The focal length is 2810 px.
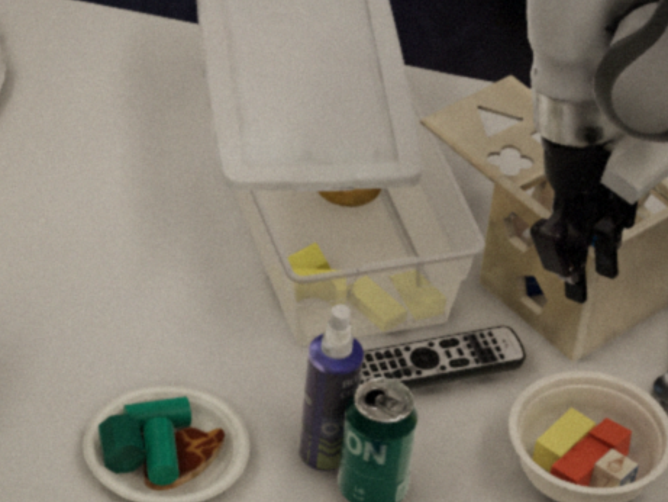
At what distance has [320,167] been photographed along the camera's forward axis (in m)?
2.736

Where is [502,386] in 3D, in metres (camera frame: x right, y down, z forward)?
(0.163, 0.131, 2.716)

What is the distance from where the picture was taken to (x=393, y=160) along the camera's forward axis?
2761mm

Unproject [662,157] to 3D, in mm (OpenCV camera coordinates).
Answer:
(287, -82, 2450)

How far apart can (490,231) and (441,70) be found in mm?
1504

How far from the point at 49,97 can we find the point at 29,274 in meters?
0.272

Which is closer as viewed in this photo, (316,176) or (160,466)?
(160,466)

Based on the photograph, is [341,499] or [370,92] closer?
[341,499]

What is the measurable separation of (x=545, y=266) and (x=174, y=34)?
2.242 feet

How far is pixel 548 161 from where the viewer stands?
251.2 centimetres

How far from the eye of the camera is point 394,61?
9.397 feet

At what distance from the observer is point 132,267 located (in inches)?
110.07

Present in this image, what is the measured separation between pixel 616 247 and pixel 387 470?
0.982 ft

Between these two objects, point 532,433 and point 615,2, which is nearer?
point 615,2

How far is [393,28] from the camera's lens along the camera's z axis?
114.33 inches

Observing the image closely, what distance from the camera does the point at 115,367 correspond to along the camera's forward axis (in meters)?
2.693

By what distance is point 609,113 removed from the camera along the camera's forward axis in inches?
92.63

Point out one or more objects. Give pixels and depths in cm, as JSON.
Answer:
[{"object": "green soda can", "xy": [376, 431], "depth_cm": 250.7}, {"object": "white bin lid", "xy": [273, 55], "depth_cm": 286.4}]
